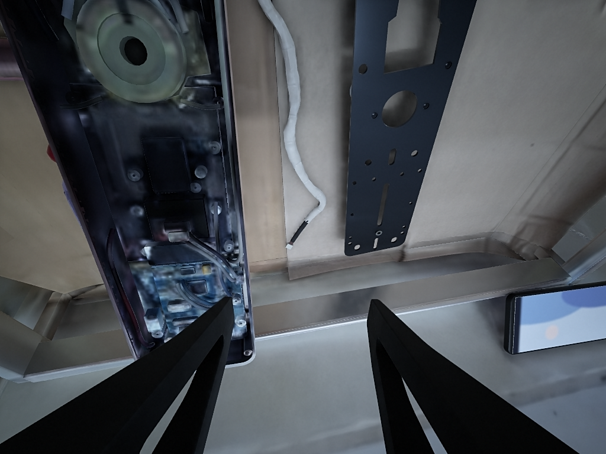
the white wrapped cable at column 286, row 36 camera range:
7 inches.
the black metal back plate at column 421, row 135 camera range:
8 inches.
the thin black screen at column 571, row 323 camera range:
13 inches.
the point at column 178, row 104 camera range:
5 inches.
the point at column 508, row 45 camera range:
8 inches.
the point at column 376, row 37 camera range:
6 inches.
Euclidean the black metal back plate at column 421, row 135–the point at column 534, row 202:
9 inches.
